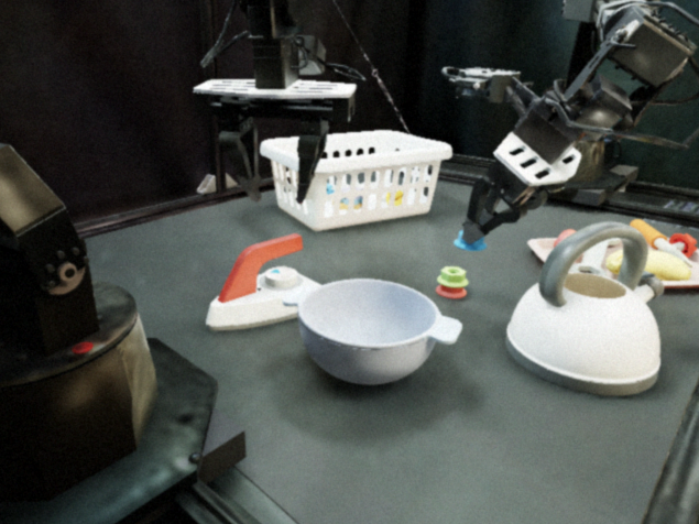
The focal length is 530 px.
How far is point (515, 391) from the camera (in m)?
0.43
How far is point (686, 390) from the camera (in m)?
0.43
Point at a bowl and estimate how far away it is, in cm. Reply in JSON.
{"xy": [367, 319], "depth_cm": 50.1}
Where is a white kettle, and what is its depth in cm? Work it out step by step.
Position in the image: (581, 339)
Opposite edges: (581, 392), (588, 225)
Span in pixels = sqrt((588 - 581)**2 + (392 - 225)**2) = 167 px
True span ~ 13.6 cm
Depth = focal length * true span / span in pixels = 530 * 13.6 / 167 = 43.2 cm
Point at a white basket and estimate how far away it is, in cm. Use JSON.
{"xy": [411, 159], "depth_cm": 79.1}
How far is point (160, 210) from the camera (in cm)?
84.9
